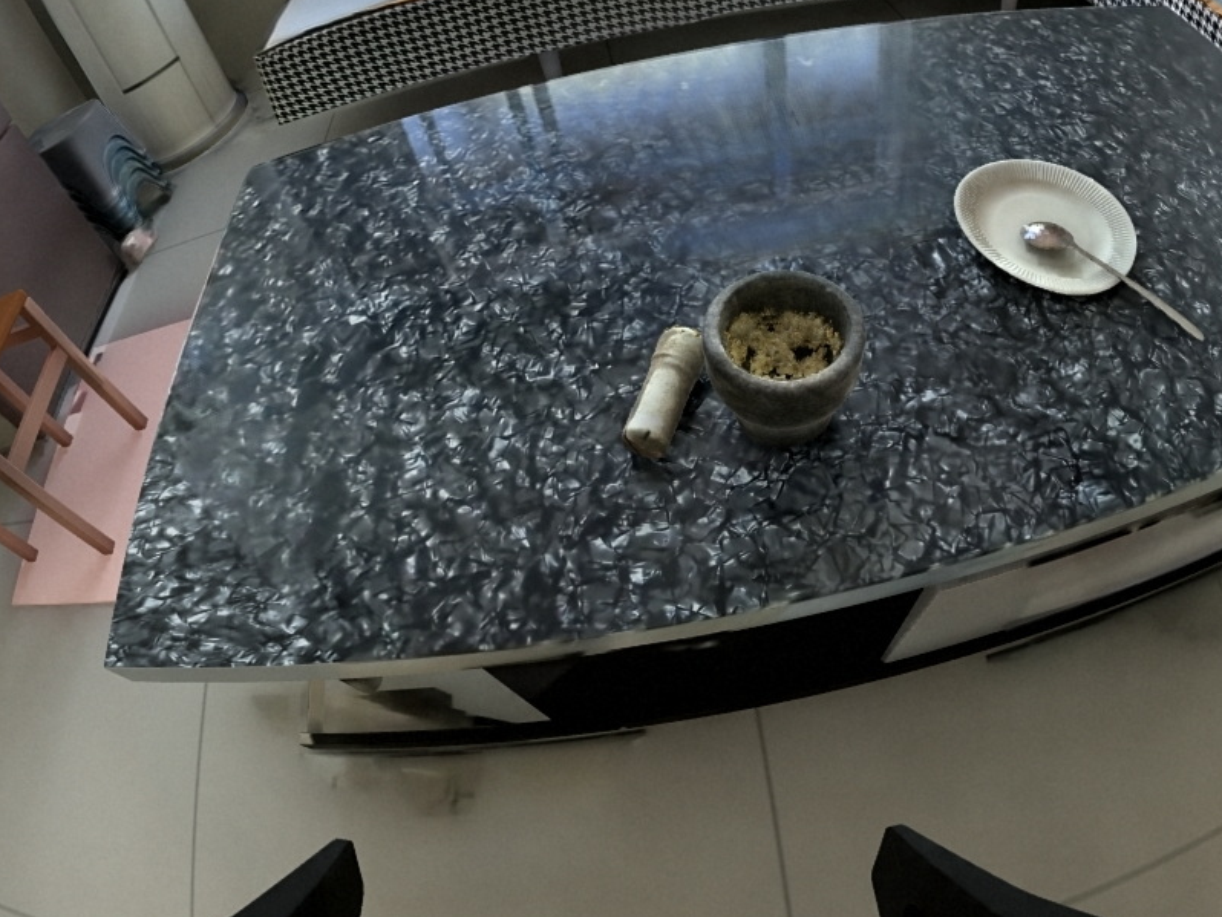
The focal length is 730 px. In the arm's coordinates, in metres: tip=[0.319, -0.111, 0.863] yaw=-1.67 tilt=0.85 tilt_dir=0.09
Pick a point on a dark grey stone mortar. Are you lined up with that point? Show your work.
Dark grey stone mortar: at (743, 313)
Spot straight below the gripper: (728, 850)
Error right in the picture ≈ 0.057 m
Error up in the picture ≈ 0.342 m
Picture right, in the arm's axes = (cos(yaw), sin(yaw)) = (cos(-1.67), sin(-1.67)) = (-0.099, -0.995)
Picture up, in the arm's axes = (-sin(yaw), cos(yaw)) = (0.995, -0.099)
Move = error right · picture right + error up · picture up = 0.057 · (-0.099, -0.995) + 0.342 · (0.995, -0.099) = (0.335, -0.091) m
Target = tip + move = (0.319, -0.111) + (0.335, -0.091) = (0.654, -0.202) m
Length of the move = √(0.335² + (-0.091)²) = 0.347 m
Lined up (within 0.02 m)? 0.347 ≥ 0.02, so no
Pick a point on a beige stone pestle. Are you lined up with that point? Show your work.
Beige stone pestle: at (659, 414)
Spot straight below the gripper: (728, 850)
Error right in the picture ≈ -0.011 m
Error up in the picture ≈ 0.294 m
Picture right, in the arm's axes = (cos(yaw), sin(yaw)) = (cos(-1.67), sin(-1.67)) = (-0.099, -0.995)
Picture up, in the arm's axes = (-sin(yaw), cos(yaw)) = (0.995, -0.099)
Move = error right · picture right + error up · picture up = -0.011 · (-0.099, -0.995) + 0.294 · (0.995, -0.099) = (0.294, -0.018) m
Target = tip + move = (0.319, -0.111) + (0.294, -0.018) = (0.613, -0.129) m
Length of the move = √(0.294² + (-0.018)²) = 0.295 m
Lined up (within 0.02 m)? 0.295 ≥ 0.02, so no
